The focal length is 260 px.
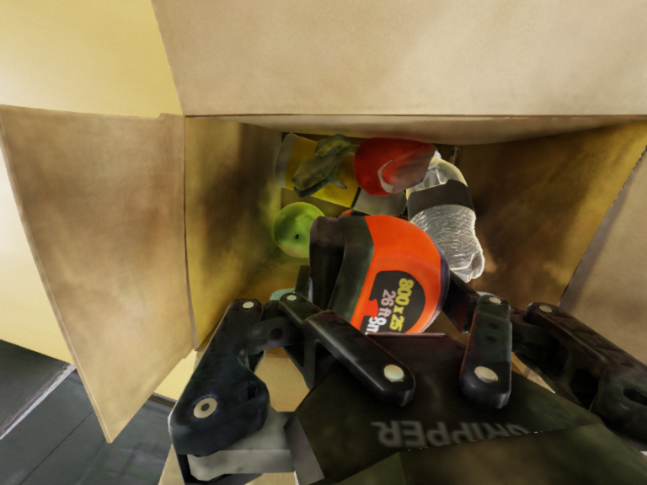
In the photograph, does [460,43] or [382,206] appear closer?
[460,43]

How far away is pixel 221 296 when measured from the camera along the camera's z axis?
8.82 inches

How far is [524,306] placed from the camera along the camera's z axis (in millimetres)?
182

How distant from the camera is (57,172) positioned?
0.089 metres

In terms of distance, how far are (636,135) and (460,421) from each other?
0.561 ft

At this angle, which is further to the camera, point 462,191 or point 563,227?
point 462,191

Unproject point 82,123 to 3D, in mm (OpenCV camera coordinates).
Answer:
(-87, -43, 93)

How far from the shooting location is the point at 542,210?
179 millimetres

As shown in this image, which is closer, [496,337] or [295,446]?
[295,446]

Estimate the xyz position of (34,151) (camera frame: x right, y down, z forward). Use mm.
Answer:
(-91, -29, 81)

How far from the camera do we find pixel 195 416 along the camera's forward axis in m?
0.063

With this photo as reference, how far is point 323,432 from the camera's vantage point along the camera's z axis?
6.2 cm

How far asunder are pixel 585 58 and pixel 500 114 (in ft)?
0.114

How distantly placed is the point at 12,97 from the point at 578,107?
0.644 m

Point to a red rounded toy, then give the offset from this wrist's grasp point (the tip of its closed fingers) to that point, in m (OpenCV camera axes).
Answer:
(371,161), offset (0.015, -0.096, 0.070)

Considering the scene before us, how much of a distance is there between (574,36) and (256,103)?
14.2 cm

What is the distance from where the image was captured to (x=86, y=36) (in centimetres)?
33.9

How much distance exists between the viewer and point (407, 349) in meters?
0.091
